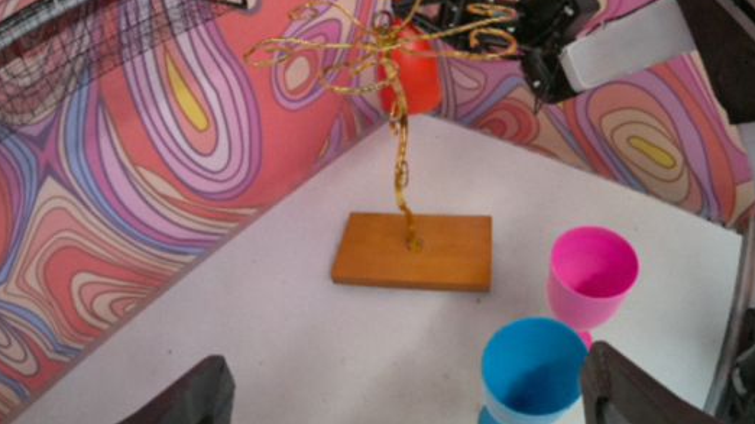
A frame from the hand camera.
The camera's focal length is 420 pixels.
Compute the depth of the pink wine glass at pixel (577, 256) in camera coordinates. (in cm) Answer: Somewhere near 38.7 centimeters.
left or right for the blue wine glass at pixel (532, 395) Answer: That's right.
Distance from the end of the fingers to the black wire basket at pixel (45, 2), please. (in cm) Answer: roughly 35.9 centimeters
Is the blue wine glass at pixel (532, 395) beyond where the jaws end up after a 20 centimeters advance along their pointing direction? Yes or no? Answer: No
Tell the distance of the fingers tips to the wine glass rack at pixel (399, 261). (in cm) Answer: Around 45.0 centimeters, I'd say.
